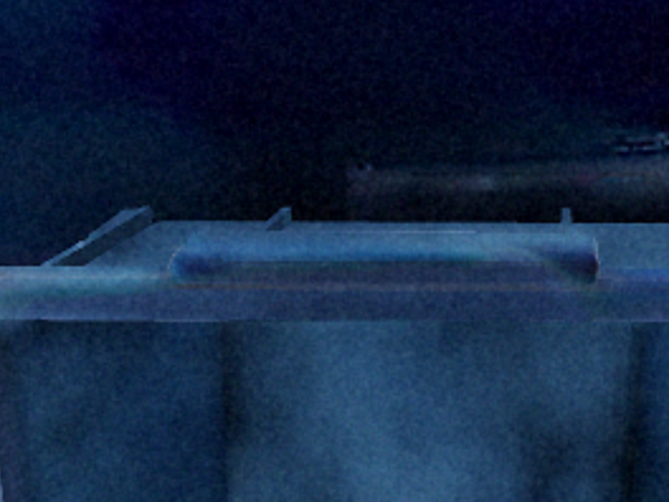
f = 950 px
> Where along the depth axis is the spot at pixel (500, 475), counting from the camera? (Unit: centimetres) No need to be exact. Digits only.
17
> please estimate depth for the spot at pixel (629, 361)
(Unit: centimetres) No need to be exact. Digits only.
16
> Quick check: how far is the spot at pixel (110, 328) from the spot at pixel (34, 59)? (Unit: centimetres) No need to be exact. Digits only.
5
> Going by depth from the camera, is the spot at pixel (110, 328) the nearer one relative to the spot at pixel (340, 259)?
No.
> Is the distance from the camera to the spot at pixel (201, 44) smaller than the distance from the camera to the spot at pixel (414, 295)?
No.
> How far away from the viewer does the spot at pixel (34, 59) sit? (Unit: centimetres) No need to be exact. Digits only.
15
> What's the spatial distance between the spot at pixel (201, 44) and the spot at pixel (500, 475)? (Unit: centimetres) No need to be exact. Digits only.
9
